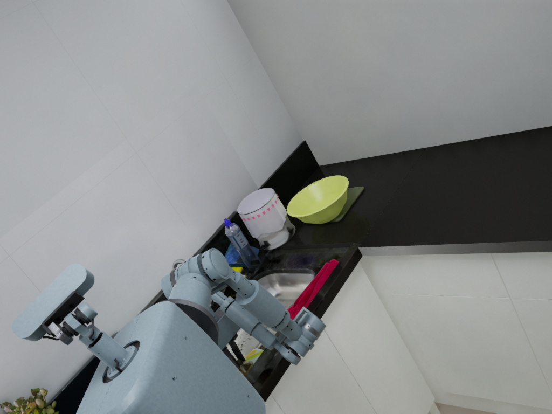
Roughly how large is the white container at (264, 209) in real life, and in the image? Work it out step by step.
Real size ≈ 25.0 cm
Edge pixels: (251, 193), (281, 245)
Apparent size = √((281 − 251)² + (245 − 193)²) = 60 px
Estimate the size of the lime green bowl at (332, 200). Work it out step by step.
Real size ≈ 24.1 cm
Edge pixels: (291, 216), (347, 189)
Apparent size = √((347 − 291)² + (216 − 189)²) = 62 px
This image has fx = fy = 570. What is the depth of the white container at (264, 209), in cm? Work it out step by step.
Distance = focal length × real size ÷ apparent size = 570 × 25.0 ÷ 60 = 237.5 cm
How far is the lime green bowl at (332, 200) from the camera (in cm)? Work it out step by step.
Distance = focal length × real size ÷ apparent size = 570 × 24.1 ÷ 62 = 221.6 cm
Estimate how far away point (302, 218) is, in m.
2.227
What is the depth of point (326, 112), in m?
2.592
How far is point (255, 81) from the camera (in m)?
2.586
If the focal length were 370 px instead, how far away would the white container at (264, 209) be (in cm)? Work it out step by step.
Distance = focal length × real size ÷ apparent size = 370 × 25.0 ÷ 60 = 154.2 cm
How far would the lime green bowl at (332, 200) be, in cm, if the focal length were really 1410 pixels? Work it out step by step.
Distance = focal length × real size ÷ apparent size = 1410 × 24.1 ÷ 62 = 548.1 cm
